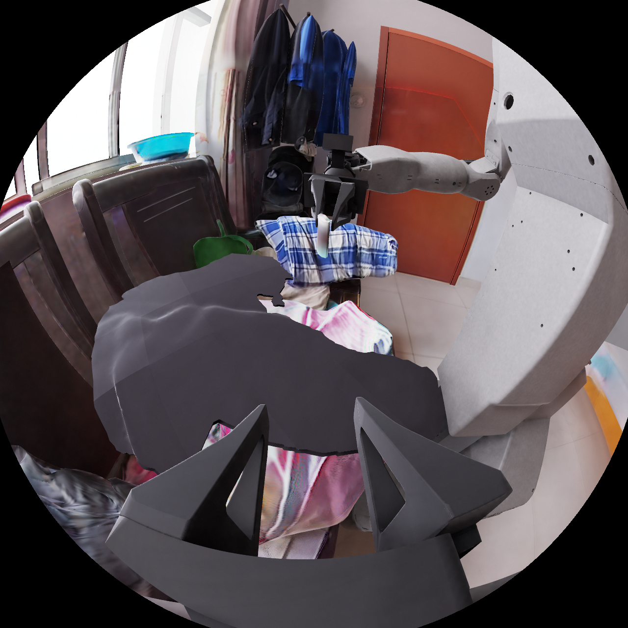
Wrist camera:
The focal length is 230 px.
**Question:** Who's farther from the camera here, the black garment at 305,128 or the spot at pixel 515,443? Answer in JSON.
**Answer:** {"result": "black garment at 305,128"}

**Question:** Who's farther from the camera here, the white rounded block at 324,224 or the spot at pixel 134,362? Answer in JSON.
**Answer:** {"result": "white rounded block at 324,224"}

**Question:** Who's farther from the camera here, the spot at pixel 73,381 or the spot at pixel 282,482? Answer in JSON.
**Answer:** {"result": "spot at pixel 73,381"}

**Question:** Who's farther from the camera here, the spot at pixel 490,407 or the spot at pixel 571,329? Answer in JSON.
**Answer:** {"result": "spot at pixel 490,407"}

